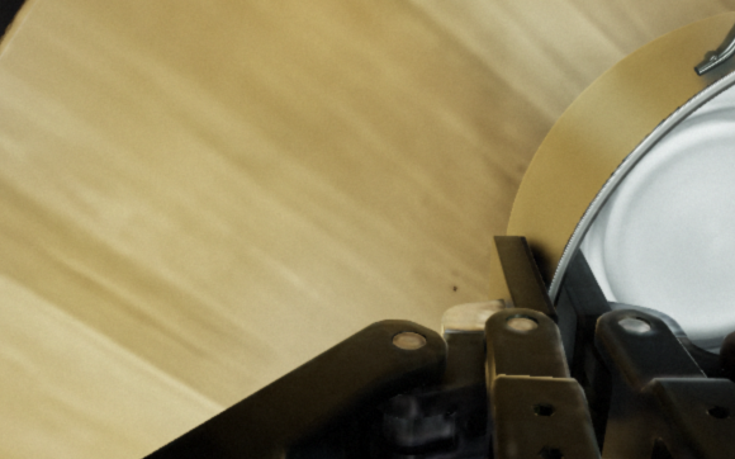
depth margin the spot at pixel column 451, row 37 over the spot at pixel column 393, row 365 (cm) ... 10.8
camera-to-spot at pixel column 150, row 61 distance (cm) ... 22.2
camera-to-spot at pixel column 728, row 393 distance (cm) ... 10.2
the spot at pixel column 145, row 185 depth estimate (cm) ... 23.4
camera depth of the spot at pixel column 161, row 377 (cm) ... 25.7
